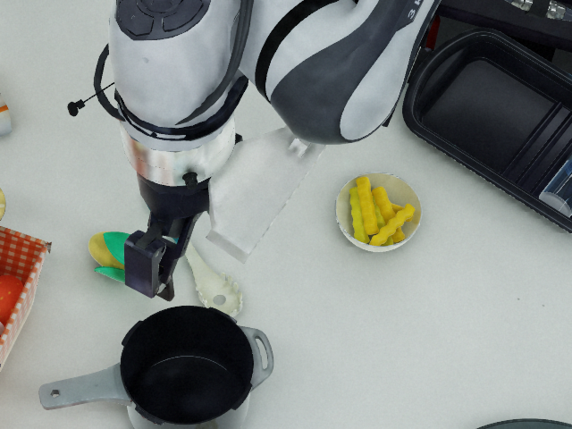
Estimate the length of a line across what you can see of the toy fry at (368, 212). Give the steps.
True size ≈ 5.5 cm
Edge pixels: (362, 177), (372, 234)
Size in the image = √((372 - 362)² + (234 - 177)²) = 58 px
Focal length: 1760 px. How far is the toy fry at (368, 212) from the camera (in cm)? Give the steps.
Depth = focal length · true size / size in the image = 1760 · 5.5 / 58 = 166.9 cm
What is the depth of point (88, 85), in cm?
175.7
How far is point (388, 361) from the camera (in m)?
1.62
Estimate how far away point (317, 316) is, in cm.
164.0
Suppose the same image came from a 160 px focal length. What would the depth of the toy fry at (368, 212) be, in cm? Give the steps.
Depth = focal length · true size / size in the image = 160 · 5.5 / 58 = 15.2 cm
